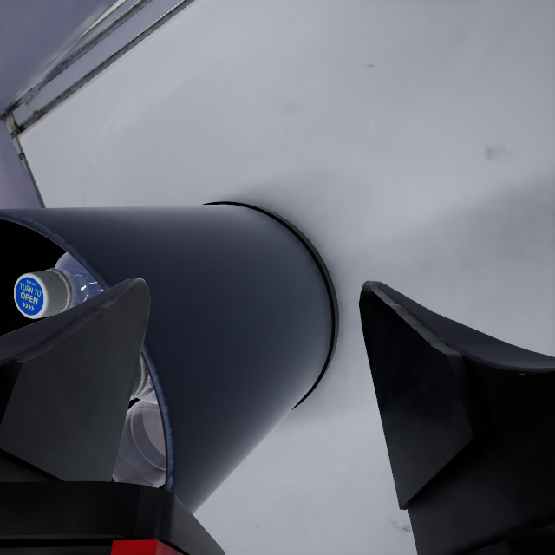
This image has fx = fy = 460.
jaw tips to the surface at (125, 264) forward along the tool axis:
5 centimetres
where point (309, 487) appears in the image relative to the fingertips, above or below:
below
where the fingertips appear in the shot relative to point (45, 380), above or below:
above
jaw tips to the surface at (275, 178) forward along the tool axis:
26 centimetres
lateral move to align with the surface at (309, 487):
4 centimetres right
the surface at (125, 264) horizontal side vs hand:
left
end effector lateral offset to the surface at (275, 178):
1 centimetre right
